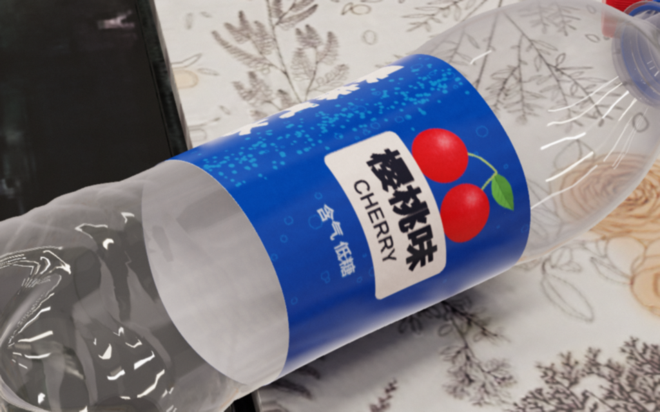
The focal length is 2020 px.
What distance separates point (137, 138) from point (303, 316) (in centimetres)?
13.2

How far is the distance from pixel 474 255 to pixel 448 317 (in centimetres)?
3.1

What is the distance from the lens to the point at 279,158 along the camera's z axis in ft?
1.52

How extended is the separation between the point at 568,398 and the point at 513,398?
1.3 centimetres

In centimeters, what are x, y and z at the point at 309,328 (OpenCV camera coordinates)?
(-0.5, 2.8, 46.1)

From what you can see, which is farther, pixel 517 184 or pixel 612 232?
pixel 612 232

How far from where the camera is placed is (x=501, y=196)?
0.49m

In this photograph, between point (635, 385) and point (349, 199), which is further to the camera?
point (635, 385)

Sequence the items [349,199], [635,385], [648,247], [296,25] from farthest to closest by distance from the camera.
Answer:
[296,25] > [648,247] > [635,385] > [349,199]

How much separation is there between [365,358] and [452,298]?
0.108ft

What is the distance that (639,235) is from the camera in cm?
54.2

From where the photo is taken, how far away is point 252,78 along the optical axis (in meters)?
0.60

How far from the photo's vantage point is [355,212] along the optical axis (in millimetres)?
464

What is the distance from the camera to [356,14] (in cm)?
63.2

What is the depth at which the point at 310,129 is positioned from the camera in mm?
474

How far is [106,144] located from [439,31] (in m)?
0.12

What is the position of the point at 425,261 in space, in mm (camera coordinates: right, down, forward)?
(23, 13, 478)

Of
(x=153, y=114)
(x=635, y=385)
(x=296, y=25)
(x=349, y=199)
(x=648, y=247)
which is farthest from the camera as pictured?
(x=296, y=25)

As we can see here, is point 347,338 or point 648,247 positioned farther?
point 648,247

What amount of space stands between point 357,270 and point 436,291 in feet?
0.10

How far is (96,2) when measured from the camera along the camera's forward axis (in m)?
0.63

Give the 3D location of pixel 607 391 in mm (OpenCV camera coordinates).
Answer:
(68, 45, 493)

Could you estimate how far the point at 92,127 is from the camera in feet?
1.89
